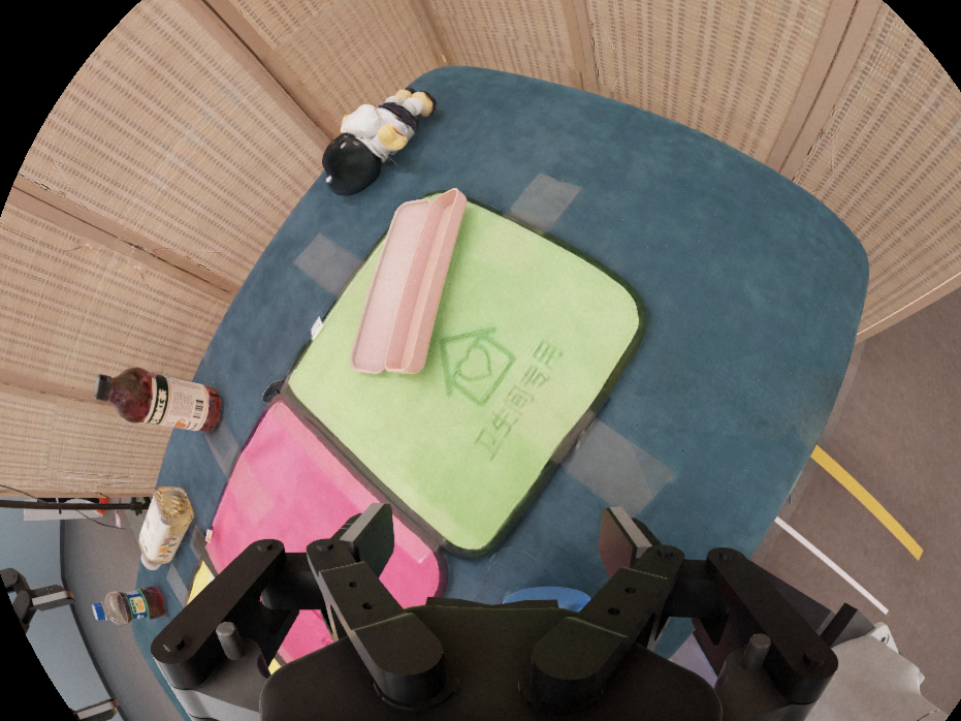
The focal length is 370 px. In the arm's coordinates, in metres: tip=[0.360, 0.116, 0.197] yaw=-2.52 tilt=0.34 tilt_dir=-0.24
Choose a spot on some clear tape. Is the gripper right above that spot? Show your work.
Clear tape: at (621, 467)
Going straight down, the gripper lands at: (544, 490)
Error right in the picture ~ 0.065 m
Error up in the picture ~ 0.020 m
Picture right, in the arm's axes = (cos(yaw), sin(yaw)) = (cos(-2.52), sin(-2.52)) = (-0.813, -0.582)
Picture up, in the arm's axes = (-sin(yaw), cos(yaw)) = (0.582, -0.813)
Move = error right * picture right + error up * picture up = 0.065 * (-0.813, -0.582) + 0.020 * (0.582, -0.813) = (-0.041, -0.054) m
Target = tip + move = (0.360, 0.116) + (-0.041, -0.054) = (0.319, 0.062) m
Length of the move = sqrt((-0.041)**2 + (-0.054)**2) = 0.068 m
Lined up (within 0.02 m)? 0.068 >= 0.02, so no
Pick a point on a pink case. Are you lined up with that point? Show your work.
Pink case: at (409, 238)
Going straight down, the gripper lands at: (544, 490)
Error right in the picture ~ -0.143 m
Error up in the picture ~ 0.255 m
Picture right, in the arm's axes = (cos(yaw), sin(yaw)) = (cos(-2.52), sin(-2.52)) = (-0.813, -0.582)
Picture up, in the arm's axes = (-sin(yaw), cos(yaw)) = (0.582, -0.813)
Move = error right * picture right + error up * picture up = -0.143 * (-0.813, -0.582) + 0.255 * (0.582, -0.813) = (0.265, -0.124) m
Target = tip + move = (0.360, 0.116) + (0.265, -0.124) = (0.625, -0.008) m
Length of the move = sqrt(0.265**2 + (-0.124)**2) = 0.293 m
Lined up (within 0.02 m)? 0.293 >= 0.02, so no
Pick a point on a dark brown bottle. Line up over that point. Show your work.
Dark brown bottle: at (134, 397)
Going straight down, the gripper lands at: (544, 490)
Error right in the picture ~ -0.439 m
Error up in the picture ~ 0.064 m
Picture right, in the arm's axes = (cos(yaw), sin(yaw)) = (cos(-2.52), sin(-2.52)) = (-0.813, -0.582)
Picture up, in the arm's axes = (-sin(yaw), cos(yaw)) = (0.582, -0.813)
Move = error right * picture right + error up * picture up = -0.439 * (-0.813, -0.582) + 0.064 * (0.582, -0.813) = (0.394, 0.203) m
Target = tip + move = (0.360, 0.116) + (0.394, 0.203) = (0.754, 0.319) m
Length of the move = sqrt(0.394**2 + 0.203**2) = 0.443 m
Already lined up (within 0.02 m)? 0.443 >= 0.02, so no
